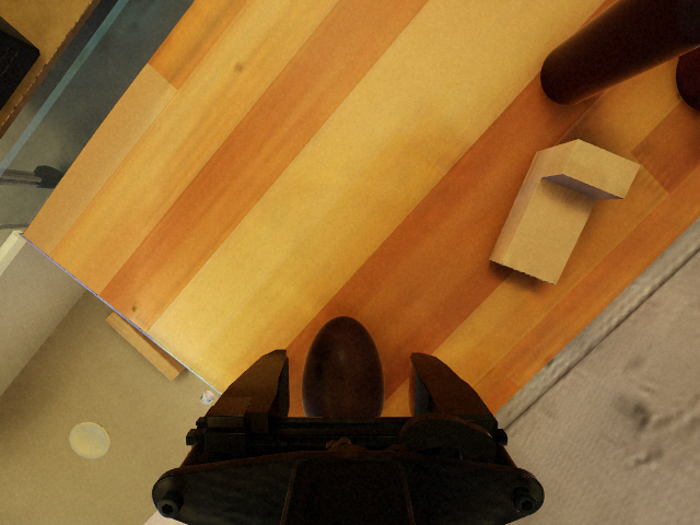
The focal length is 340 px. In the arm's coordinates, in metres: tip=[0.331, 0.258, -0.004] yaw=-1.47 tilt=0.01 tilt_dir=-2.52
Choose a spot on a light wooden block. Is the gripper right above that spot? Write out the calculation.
Light wooden block: at (543, 205)
Going straight down, the gripper lands at: (349, 353)
Offset right in the image: about 0.087 m
Offset up in the image: about 0.078 m
Image right, in the arm's axes = (cos(yaw), sin(yaw)) = (cos(-1.47), sin(-1.47)) = (0.101, -0.995)
Image up, in the arm's axes = (-sin(yaw), cos(yaw)) = (0.995, 0.101)
Move = offset right * image right + offset up * image up = 0.087 * (0.101, -0.995) + 0.078 * (0.995, 0.101) = (0.086, -0.079) m
New position = tip + move = (0.331, 0.258) + (0.086, -0.079) = (0.417, 0.179) m
Length of the move = sqrt(0.086^2 + (-0.079)^2) = 0.117 m
Lined up (within 0.02 m)? 0.117 >= 0.02, so no
